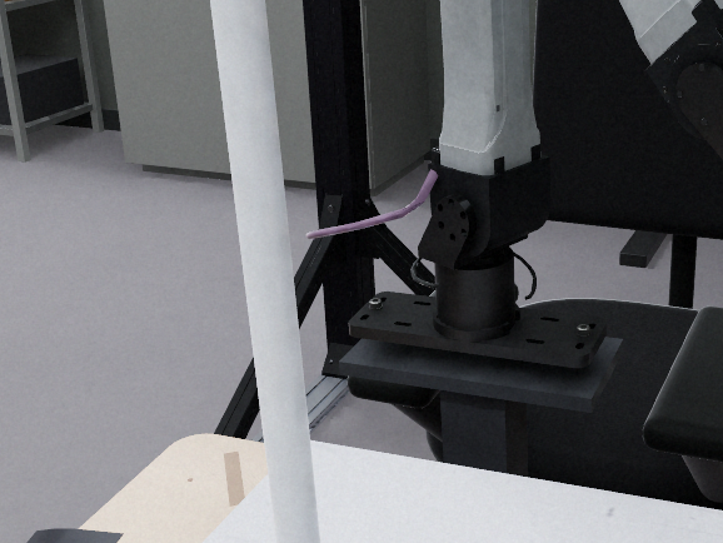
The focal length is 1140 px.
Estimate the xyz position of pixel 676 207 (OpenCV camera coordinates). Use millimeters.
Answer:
(427, -87, 1515)

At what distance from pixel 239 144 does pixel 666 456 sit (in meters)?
0.895

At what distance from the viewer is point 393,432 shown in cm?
218.7

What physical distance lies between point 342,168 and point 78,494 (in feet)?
2.516

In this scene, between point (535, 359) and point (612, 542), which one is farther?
point (535, 359)

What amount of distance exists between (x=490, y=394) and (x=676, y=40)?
0.340 m

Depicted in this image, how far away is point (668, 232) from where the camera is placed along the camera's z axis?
153.8 centimetres

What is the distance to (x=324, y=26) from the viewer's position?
2.130 m

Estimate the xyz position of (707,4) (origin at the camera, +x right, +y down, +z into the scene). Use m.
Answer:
(0.192, -0.149, 0.618)

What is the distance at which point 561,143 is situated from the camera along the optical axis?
1.567 meters

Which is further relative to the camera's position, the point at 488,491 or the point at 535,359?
the point at 535,359

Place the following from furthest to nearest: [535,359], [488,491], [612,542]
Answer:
[535,359] → [488,491] → [612,542]

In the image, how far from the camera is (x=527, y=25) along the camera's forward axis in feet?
2.590

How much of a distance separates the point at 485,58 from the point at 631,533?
0.330m

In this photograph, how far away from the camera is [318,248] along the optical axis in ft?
7.311

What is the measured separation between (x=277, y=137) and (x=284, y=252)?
0.147 feet

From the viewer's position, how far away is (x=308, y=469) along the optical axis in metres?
0.478

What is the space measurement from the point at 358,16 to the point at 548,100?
0.706 m

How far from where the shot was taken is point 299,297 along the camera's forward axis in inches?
85.07

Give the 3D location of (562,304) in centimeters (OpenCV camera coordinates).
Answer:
(28.0, 4.6, 157.3)

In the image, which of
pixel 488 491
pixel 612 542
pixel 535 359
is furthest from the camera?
pixel 535 359

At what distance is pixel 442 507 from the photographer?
748 mm
